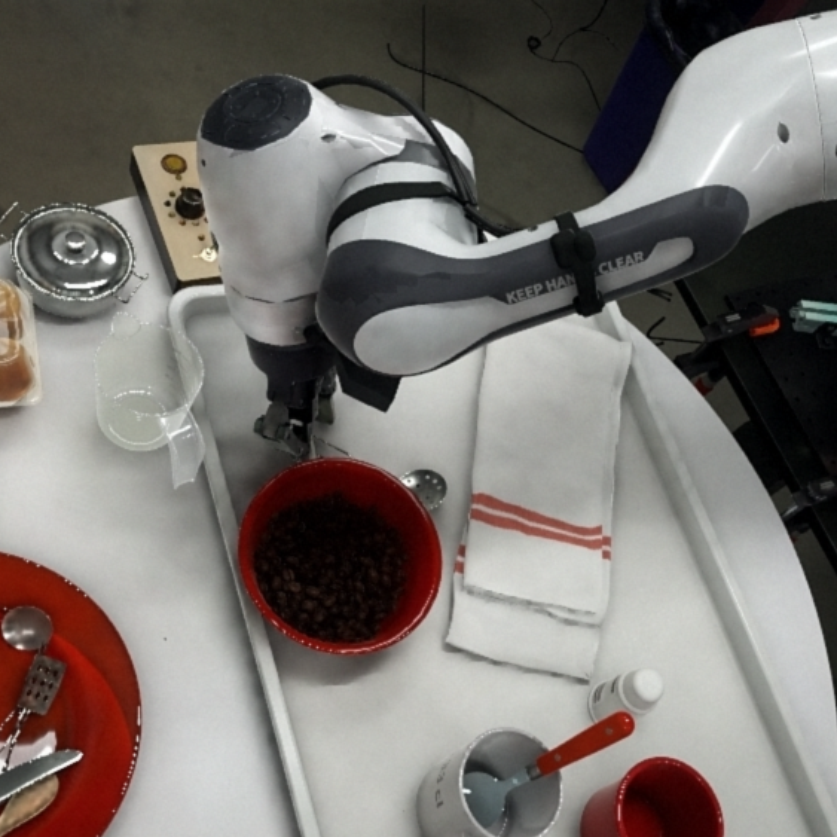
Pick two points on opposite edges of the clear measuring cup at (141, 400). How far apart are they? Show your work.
Real size ≈ 7.6 cm
Edge pixels: (96, 401), (194, 399)
Apparent size = sqrt((194 - 96)^2 + (401 - 399)^2) = 98 px
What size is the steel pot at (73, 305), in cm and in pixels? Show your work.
Real size ≈ 10.3 cm
Edge pixels: (16, 276), (126, 229)
Apparent size = sqrt((126 - 16)^2 + (276 - 229)^2) = 120 px
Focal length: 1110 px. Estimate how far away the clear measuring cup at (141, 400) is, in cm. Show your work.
Depth = focal length * real size / apparent size = 1110 * 7.6 / 98 = 86.1 cm
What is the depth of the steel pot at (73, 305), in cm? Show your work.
Depth = focal length * real size / apparent size = 1110 * 10.3 / 120 = 95.3 cm
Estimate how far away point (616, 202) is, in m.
0.636
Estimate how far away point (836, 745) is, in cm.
101.7
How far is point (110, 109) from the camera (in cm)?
197.0
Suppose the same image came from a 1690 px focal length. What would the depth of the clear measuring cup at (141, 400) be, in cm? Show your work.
Depth = focal length * real size / apparent size = 1690 * 7.6 / 98 = 131.1 cm
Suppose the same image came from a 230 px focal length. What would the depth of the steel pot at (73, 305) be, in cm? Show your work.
Depth = focal length * real size / apparent size = 230 * 10.3 / 120 = 19.7 cm
